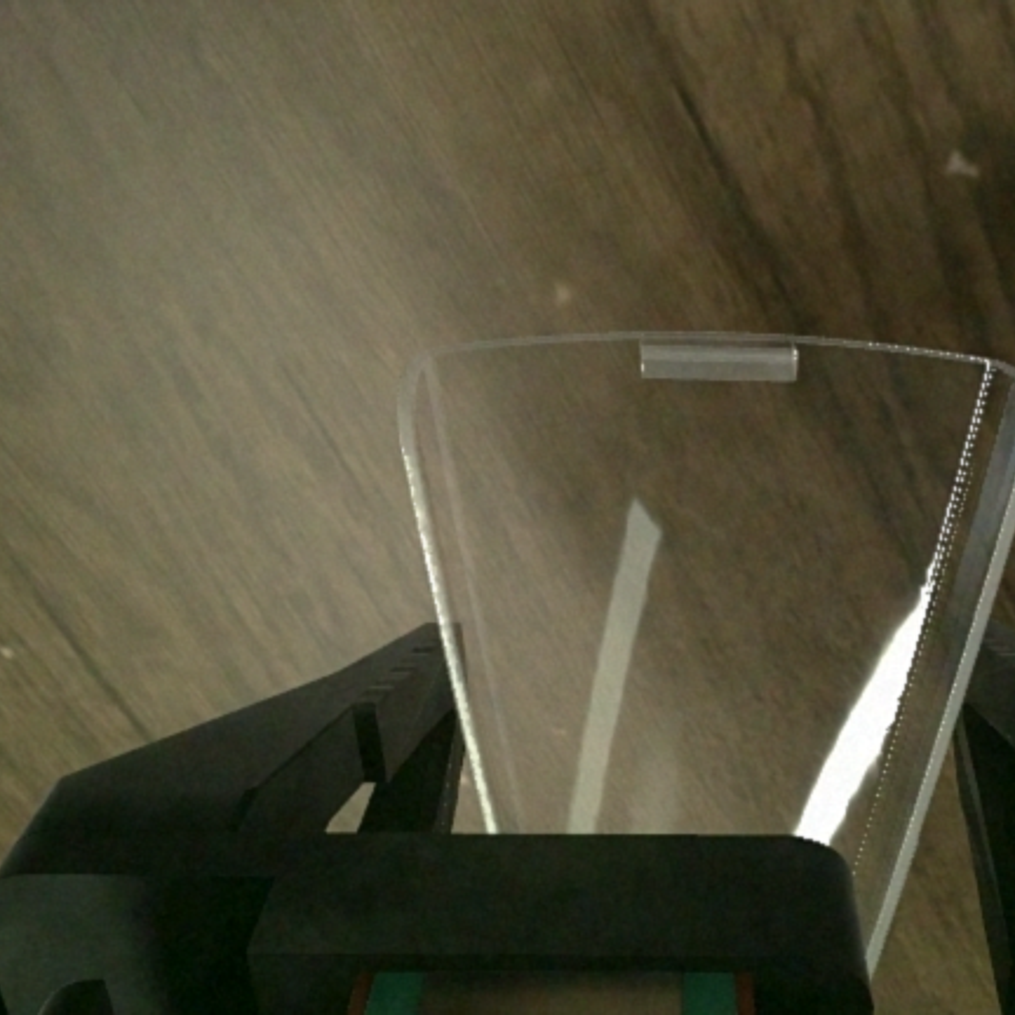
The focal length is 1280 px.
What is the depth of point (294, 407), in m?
0.205
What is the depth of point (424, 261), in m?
0.195
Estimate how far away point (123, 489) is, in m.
0.212
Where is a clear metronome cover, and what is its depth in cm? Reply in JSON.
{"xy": [828, 508], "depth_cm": 17.4}
